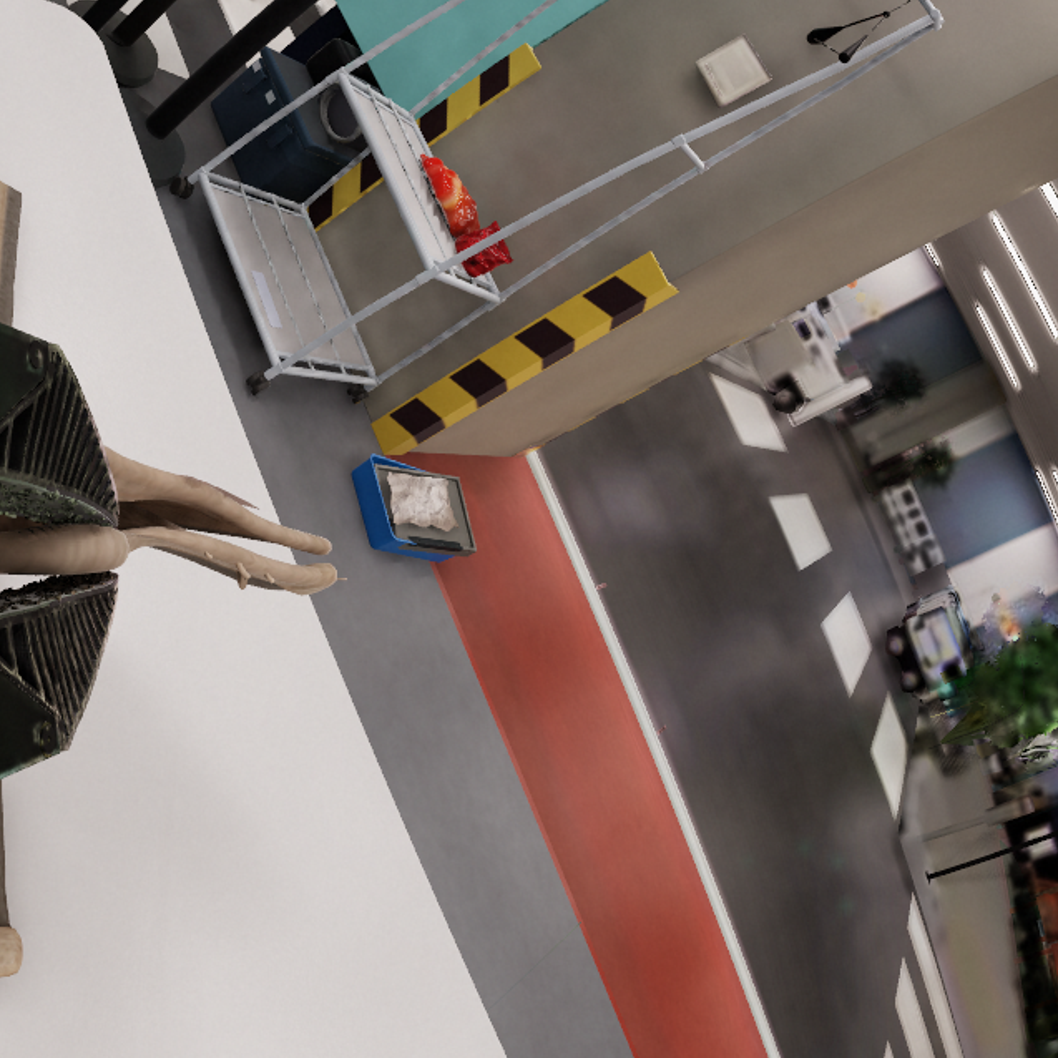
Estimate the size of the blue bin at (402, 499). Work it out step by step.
True span ≈ 23.1 cm
Opposite edges: (402, 463), (425, 559)
Apparent span = √((425 − 402)² + (559 − 463)²) = 99 px
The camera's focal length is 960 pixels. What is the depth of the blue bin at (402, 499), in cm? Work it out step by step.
Distance = focal length × true span ÷ apparent span = 960 × 23.1 ÷ 99 = 224.0 cm
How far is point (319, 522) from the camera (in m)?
1.992
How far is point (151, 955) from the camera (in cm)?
37.1
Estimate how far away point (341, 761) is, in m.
0.516
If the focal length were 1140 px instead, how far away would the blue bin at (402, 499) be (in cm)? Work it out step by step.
Distance = focal length × true span ÷ apparent span = 1140 × 23.1 ÷ 99 = 266.0 cm
